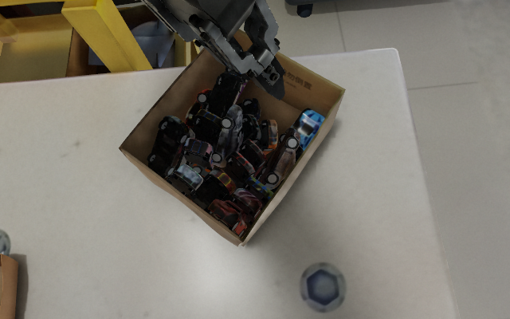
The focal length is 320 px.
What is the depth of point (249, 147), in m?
0.307
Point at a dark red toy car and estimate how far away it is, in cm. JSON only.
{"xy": [249, 204], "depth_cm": 28.5}
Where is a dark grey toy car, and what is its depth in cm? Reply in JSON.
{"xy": [230, 130], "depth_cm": 30.6}
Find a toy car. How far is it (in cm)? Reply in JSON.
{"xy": [202, 155], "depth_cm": 30.4}
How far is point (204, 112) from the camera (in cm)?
31.2
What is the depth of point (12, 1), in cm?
30.5
